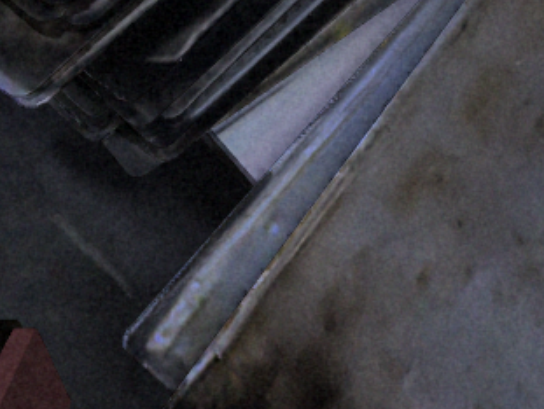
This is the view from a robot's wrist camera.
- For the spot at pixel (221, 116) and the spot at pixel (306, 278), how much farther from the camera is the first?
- Around 70 mm.
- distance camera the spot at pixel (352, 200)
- Around 303 mm.
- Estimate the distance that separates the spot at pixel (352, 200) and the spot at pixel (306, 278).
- Around 49 mm.
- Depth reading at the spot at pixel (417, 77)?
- Around 317 mm.
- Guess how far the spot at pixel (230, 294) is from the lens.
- Around 294 mm.
